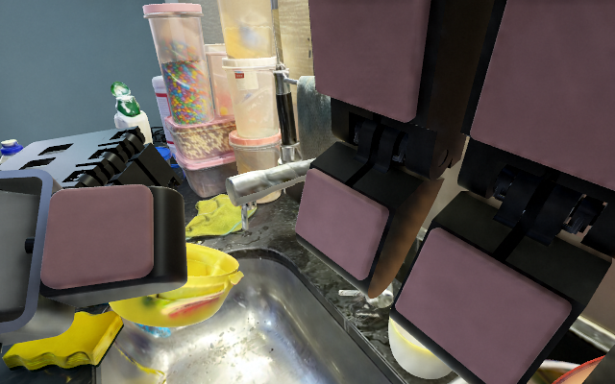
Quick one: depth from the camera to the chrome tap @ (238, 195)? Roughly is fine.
Close to 29 centimeters.
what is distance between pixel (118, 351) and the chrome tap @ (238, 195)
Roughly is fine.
Looks like 39 centimeters.
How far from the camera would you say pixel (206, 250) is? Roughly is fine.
Looks like 49 centimeters.
